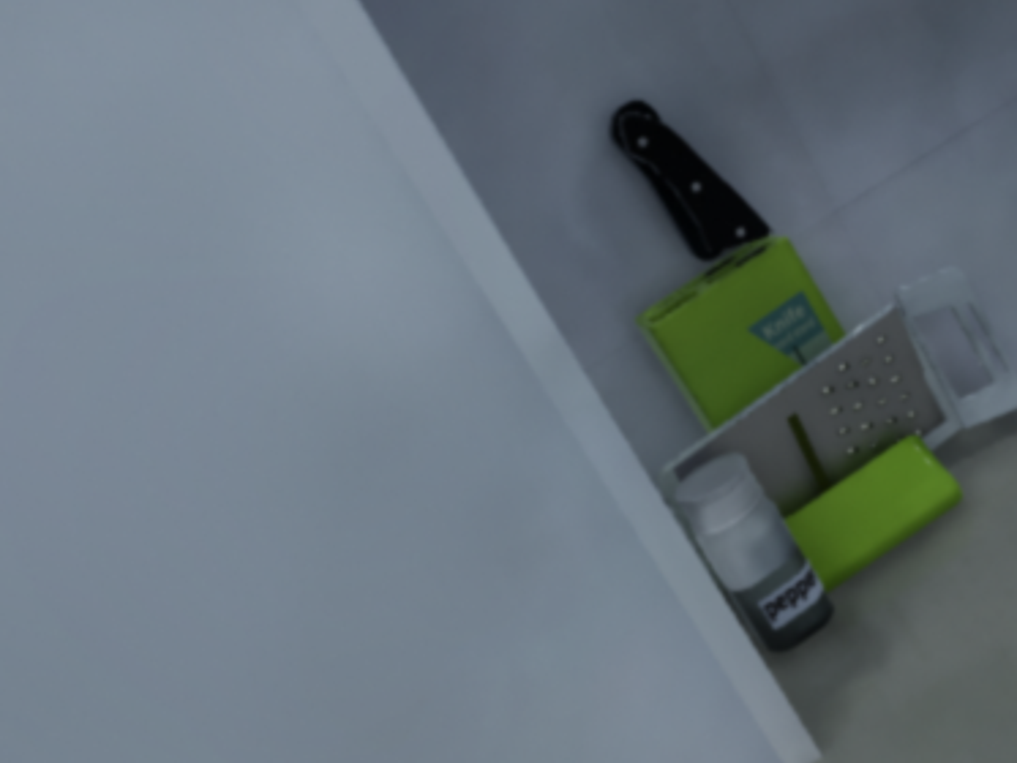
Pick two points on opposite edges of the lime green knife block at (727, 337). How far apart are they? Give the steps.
True size ≈ 11.8 cm
Endpoints: (671, 376), (814, 280)
Apparent size = √((814 - 671)² + (376 - 280)²) = 172 px
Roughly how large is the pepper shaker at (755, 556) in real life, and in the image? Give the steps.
True size ≈ 13.0 cm
Endpoints: (700, 464), (805, 639)
Apparent size = √((805 - 700)² + (639 - 464)²) = 204 px
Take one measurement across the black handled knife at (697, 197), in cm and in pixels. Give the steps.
True size ≈ 11.7 cm
Endpoints: (620, 120), (743, 243)
Apparent size = √((743 - 620)² + (243 - 120)²) = 174 px
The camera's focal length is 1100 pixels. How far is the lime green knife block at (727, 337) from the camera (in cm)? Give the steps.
Depth = focal length × true size / apparent size = 1100 × 11.8 / 172 = 75.5 cm
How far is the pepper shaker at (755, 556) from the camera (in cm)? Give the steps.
Depth = focal length × true size / apparent size = 1100 × 13.0 / 204 = 70.1 cm
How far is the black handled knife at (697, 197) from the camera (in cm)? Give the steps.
Depth = focal length × true size / apparent size = 1100 × 11.7 / 174 = 74.0 cm
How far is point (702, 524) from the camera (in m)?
0.688
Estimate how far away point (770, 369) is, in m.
0.759
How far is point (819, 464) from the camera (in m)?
0.762
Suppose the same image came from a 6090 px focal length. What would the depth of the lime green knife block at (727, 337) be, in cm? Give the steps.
Depth = focal length × true size / apparent size = 6090 × 11.8 / 172 = 417.8 cm
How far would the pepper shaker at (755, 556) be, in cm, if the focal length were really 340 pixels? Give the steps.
Depth = focal length × true size / apparent size = 340 × 13.0 / 204 = 21.7 cm
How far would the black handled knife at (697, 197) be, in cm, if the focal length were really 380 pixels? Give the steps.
Depth = focal length × true size / apparent size = 380 × 11.7 / 174 = 25.6 cm
